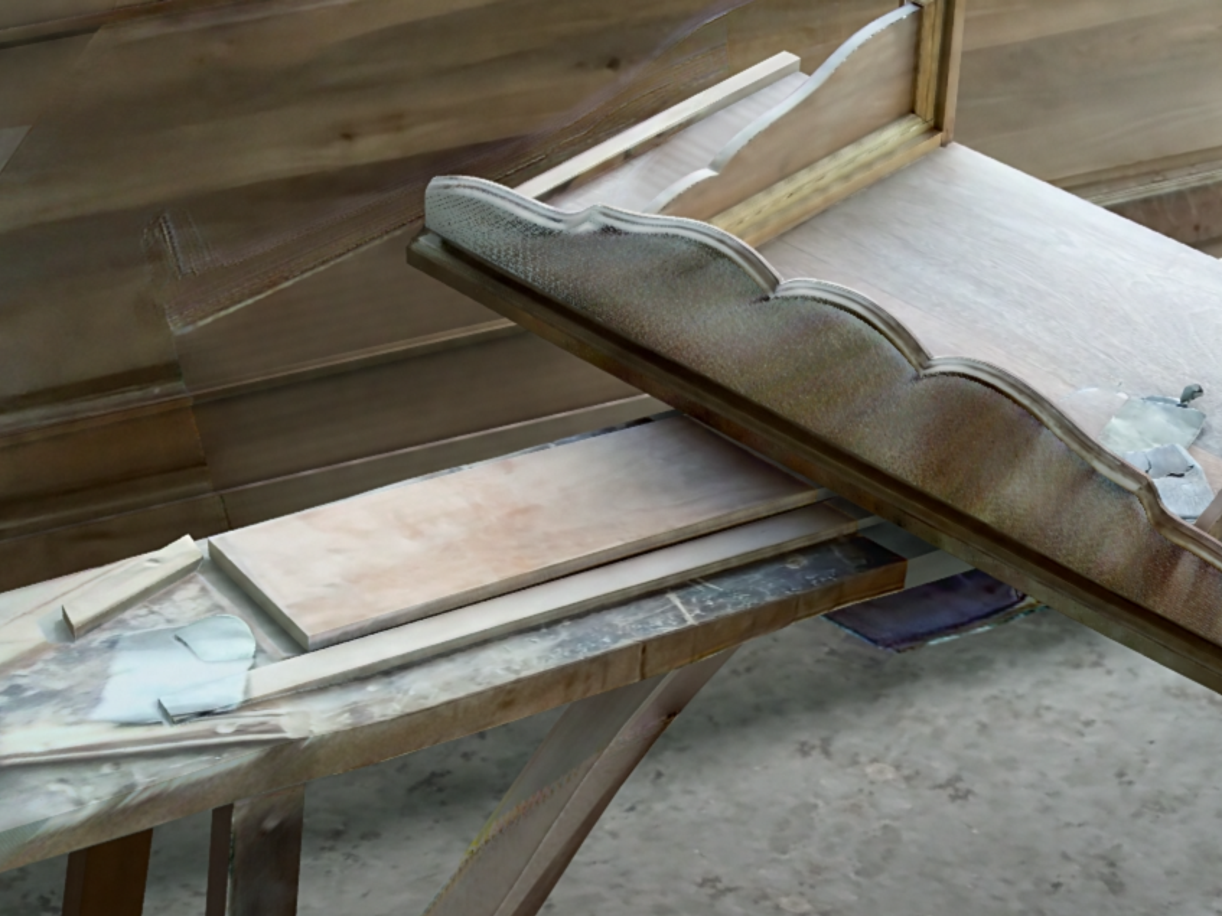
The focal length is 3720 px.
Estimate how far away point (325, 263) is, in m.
3.757
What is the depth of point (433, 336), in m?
3.821
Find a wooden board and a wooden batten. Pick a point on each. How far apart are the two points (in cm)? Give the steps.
Wooden board: pixel (417, 561), depth ≈ 303.0 cm
Wooden batten: pixel (315, 671), depth ≈ 292.7 cm
Gap across the image ≈ 11.2 cm
Depth gap = 303.0 - 292.7 = 10.3 cm
Distance = √(gap across the image² + depth gap²) = √(11.2² + 10.3²) = 15.2 cm
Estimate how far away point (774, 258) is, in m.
3.415
